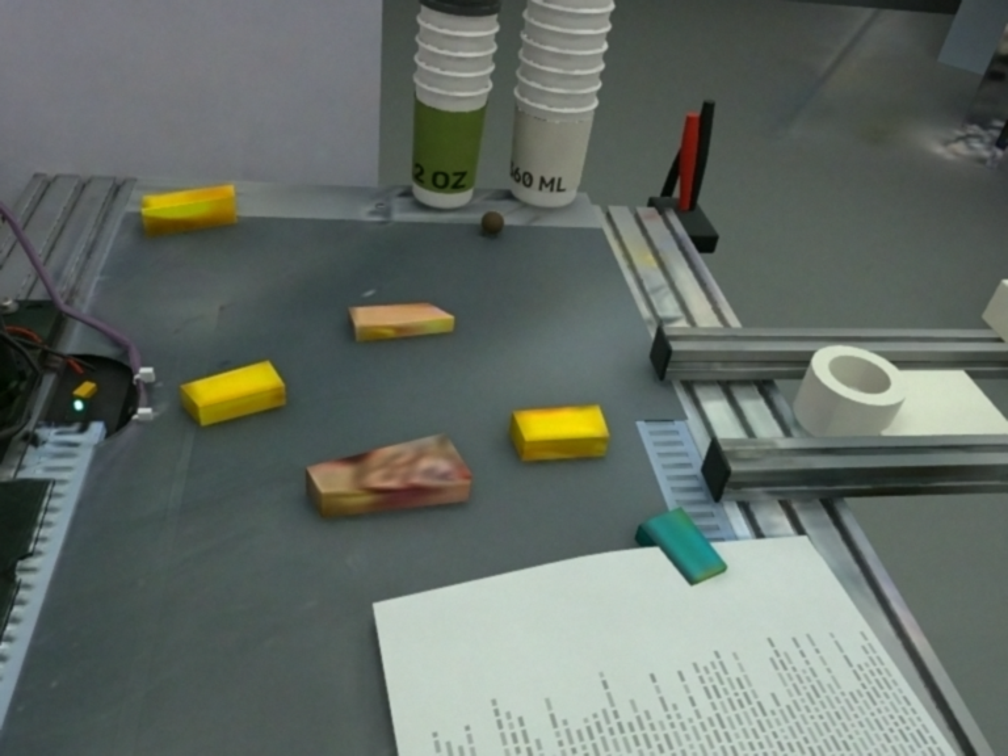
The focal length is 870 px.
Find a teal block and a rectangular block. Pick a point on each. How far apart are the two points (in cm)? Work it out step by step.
Teal block: pixel (683, 554), depth ≈ 51.0 cm
Rectangular block: pixel (394, 487), depth ≈ 51.6 cm
Gap across the image ≈ 17.5 cm
Depth gap = 51.6 - 51.0 = 0.6 cm
Total distance = sqrt(gap across the image^2 + depth gap^2) = sqrt(17.5^2 + 0.6^2) = 17.5 cm
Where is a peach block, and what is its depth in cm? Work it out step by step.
Pixel: (408, 314)
Edge pixels: (349, 324), (454, 318)
Size in pixels = sqrt((454 - 349)^2 + (324 - 318)^2) = 105 px
Actual size ≈ 8.0 cm
Distance from the camera = focal length * actual size / size in pixels = 870 * 8.0 / 105 = 66.3 cm
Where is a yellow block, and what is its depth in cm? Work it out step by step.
Pixel: (200, 202)
Edge pixels: (143, 217), (234, 205)
Size in pixels = sqrt((234 - 143)^2 + (217 - 205)^2) = 92 px
Actual size ≈ 7.6 cm
Distance from the camera = focal length * actual size / size in pixels = 870 * 7.6 / 92 = 71.9 cm
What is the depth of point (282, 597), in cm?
47.0
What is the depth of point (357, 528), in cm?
51.4
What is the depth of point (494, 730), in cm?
40.7
